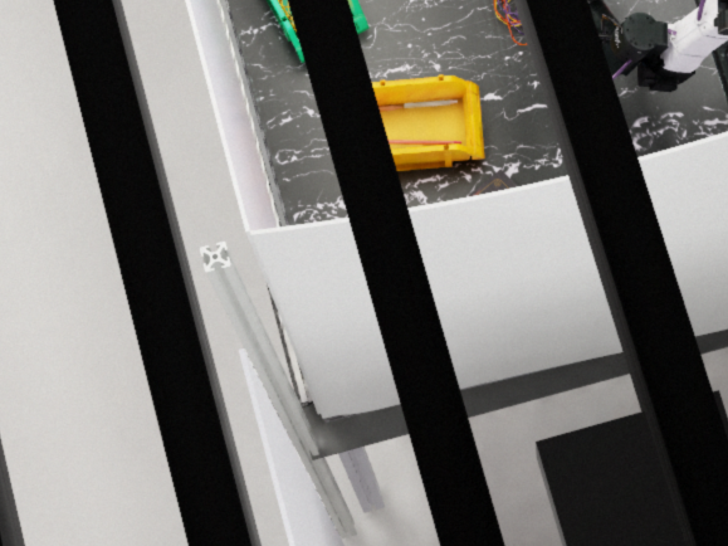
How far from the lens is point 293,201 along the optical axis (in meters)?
3.671

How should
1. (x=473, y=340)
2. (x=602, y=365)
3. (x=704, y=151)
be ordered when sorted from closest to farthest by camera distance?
1. (x=704, y=151)
2. (x=473, y=340)
3. (x=602, y=365)

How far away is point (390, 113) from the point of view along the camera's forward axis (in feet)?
12.125

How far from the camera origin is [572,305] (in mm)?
3249

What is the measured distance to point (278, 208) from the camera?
3.702 metres

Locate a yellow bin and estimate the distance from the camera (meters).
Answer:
[404, 126], 3.687 meters

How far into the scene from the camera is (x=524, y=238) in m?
2.853

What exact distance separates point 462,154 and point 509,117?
10.5cm

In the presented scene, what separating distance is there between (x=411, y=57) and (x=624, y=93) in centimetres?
33.6

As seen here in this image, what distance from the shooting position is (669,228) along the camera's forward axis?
2.979 metres

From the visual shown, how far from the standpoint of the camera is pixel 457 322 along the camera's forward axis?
319.9 centimetres

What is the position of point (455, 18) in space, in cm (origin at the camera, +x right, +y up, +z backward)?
(14.4, 39.9, -373.5)

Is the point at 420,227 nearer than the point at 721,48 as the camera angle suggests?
Yes

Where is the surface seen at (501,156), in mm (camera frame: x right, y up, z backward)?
(211, 179, -3665)

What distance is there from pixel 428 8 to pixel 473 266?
2.988 ft

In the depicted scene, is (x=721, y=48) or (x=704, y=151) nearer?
(x=704, y=151)

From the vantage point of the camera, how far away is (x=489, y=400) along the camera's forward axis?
363.8 centimetres

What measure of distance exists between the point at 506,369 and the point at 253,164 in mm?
492
